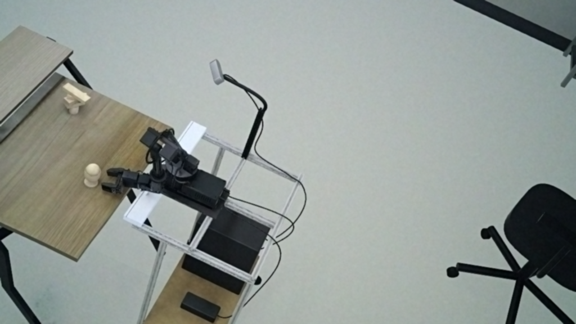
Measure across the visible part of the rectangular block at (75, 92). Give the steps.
Physical size ≈ 9.8 cm
Endpoints: (64, 85), (88, 101)
Size in pixels = √((88 - 64)² + (101 - 85)²) = 29 px
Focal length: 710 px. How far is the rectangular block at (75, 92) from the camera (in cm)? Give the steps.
Depth = focal length × physical size / size in pixels = 710 × 9.8 / 29 = 239.9 cm
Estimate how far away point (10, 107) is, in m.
2.137
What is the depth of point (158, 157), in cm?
199.9
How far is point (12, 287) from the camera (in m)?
2.217
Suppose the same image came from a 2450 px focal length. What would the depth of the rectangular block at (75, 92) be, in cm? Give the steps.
Depth = focal length × physical size / size in pixels = 2450 × 9.8 / 29 = 827.9 cm
